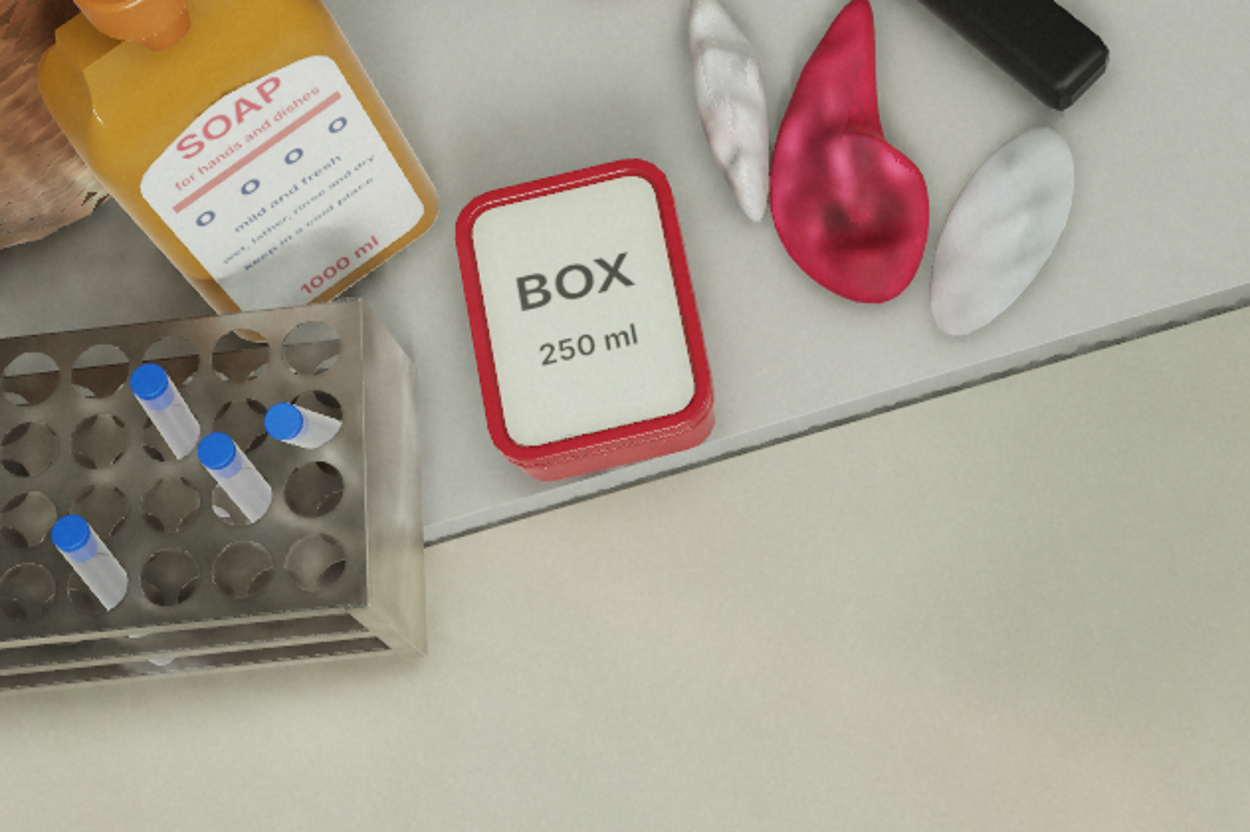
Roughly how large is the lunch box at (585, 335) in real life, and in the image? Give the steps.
True span ≈ 11.2 cm
Edges: (553, 176), (613, 467)
Apparent span = √((613 − 553)² + (467 − 176)²) = 297 px
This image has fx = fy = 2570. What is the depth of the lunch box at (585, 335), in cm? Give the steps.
Distance from the camera = focal length × true span / apparent span = 2570 × 11.2 / 297 = 96.9 cm
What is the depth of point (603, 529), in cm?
97.0
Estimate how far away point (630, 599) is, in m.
0.960
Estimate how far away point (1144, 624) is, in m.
0.932
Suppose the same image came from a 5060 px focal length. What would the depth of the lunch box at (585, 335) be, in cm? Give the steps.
Distance from the camera = focal length × true span / apparent span = 5060 × 11.2 / 297 = 190.8 cm
